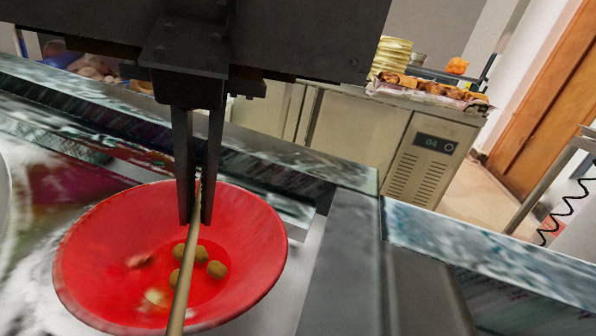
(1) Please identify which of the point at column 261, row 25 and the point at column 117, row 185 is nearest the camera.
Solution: Of the point at column 261, row 25 and the point at column 117, row 185, the one in front from the camera's view is the point at column 261, row 25.
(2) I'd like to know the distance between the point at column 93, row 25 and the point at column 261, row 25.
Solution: Straight-line distance, the point at column 93, row 25 to the point at column 261, row 25: 65 mm.
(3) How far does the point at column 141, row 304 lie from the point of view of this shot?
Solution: The point at column 141, row 304 lies at roughly 164 mm from the camera.
